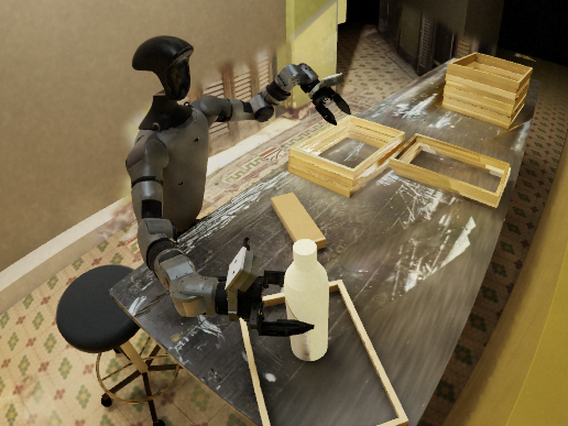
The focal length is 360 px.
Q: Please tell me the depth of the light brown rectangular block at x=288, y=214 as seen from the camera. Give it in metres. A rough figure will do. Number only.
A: 0.86
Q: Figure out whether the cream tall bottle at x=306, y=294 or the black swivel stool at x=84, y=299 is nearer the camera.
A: cream tall bottle
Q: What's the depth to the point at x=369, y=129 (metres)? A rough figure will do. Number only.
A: 1.16
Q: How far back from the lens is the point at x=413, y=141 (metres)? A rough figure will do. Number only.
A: 1.06
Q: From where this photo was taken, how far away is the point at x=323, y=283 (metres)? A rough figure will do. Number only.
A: 0.48
